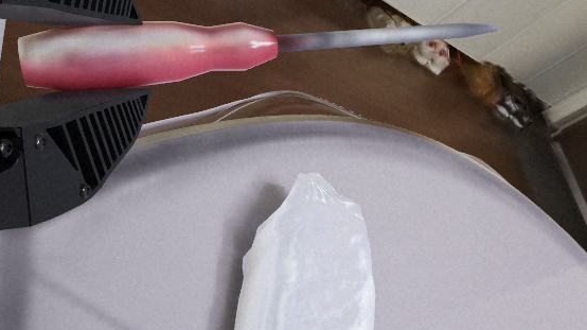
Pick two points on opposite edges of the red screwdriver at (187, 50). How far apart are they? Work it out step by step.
Physical span: about 16.6 cm
Edges: (20, 61), (485, 33)
Span in pixels = sqrt((485 - 20)^2 + (61 - 33)^2) = 466 px
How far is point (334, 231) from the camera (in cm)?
30.9
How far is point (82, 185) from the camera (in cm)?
14.2
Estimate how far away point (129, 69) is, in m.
0.173
